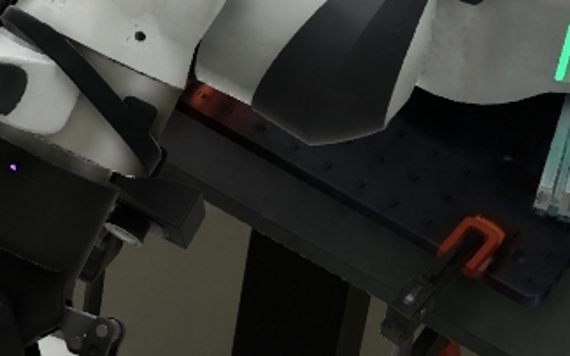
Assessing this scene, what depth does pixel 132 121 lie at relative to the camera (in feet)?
6.177

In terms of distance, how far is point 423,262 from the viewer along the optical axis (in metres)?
2.696

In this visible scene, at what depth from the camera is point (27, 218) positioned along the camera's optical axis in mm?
1887

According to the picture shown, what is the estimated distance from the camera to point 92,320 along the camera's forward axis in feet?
6.253

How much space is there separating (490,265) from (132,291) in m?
1.070

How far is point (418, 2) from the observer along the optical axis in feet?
6.432

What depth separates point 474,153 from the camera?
8.984 feet

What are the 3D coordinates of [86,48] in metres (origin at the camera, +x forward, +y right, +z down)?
(1.879, -0.090, -0.059)

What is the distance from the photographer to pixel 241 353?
2971 millimetres

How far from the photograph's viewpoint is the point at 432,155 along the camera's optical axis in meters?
2.734

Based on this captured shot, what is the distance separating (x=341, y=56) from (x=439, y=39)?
29.72 inches

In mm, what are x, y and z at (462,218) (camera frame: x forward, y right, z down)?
(2706, 115, 26)

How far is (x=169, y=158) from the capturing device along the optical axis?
2.725 meters

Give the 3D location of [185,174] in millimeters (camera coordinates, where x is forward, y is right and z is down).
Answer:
(2722, -66, -2)
